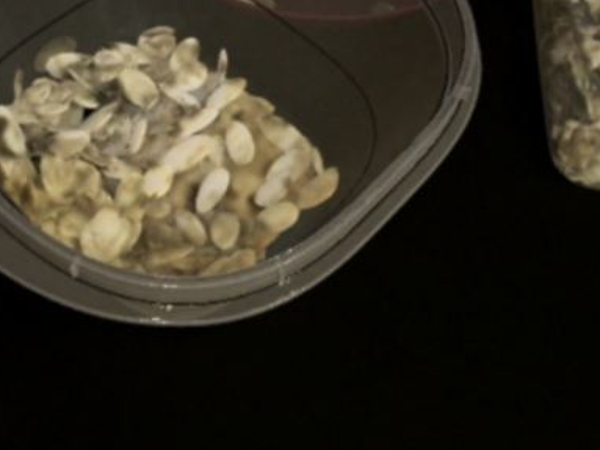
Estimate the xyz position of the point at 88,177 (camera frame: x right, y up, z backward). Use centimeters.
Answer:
(-7.1, 1.6, -28.9)

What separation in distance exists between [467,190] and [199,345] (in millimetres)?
120

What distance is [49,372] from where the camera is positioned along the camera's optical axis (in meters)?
0.283

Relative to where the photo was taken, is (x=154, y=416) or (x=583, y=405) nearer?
(x=154, y=416)

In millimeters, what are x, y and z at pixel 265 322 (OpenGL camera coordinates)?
(-12, -33, -301)

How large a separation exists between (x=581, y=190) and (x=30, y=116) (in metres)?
0.208

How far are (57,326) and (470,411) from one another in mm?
140

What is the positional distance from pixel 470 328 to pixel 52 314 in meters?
0.144

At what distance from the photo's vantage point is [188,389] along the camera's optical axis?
28.6 cm

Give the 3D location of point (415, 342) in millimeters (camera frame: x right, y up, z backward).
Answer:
(40, -40, -305)

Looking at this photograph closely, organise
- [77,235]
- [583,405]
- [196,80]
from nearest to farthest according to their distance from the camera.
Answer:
1. [77,235]
2. [583,405]
3. [196,80]

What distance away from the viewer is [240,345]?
0.971 ft

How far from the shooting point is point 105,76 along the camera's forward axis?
31.9 centimetres

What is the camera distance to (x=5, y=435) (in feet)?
0.889

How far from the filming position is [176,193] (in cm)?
31.0

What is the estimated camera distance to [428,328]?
30.8 centimetres

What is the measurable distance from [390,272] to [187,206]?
0.251 ft

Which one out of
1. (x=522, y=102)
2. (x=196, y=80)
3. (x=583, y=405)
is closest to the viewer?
(x=583, y=405)

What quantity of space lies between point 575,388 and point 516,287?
40mm

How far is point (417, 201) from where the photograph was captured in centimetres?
33.3

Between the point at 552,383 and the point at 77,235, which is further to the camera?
the point at 552,383

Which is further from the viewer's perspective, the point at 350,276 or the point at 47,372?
the point at 350,276

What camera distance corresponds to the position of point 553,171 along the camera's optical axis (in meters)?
0.348
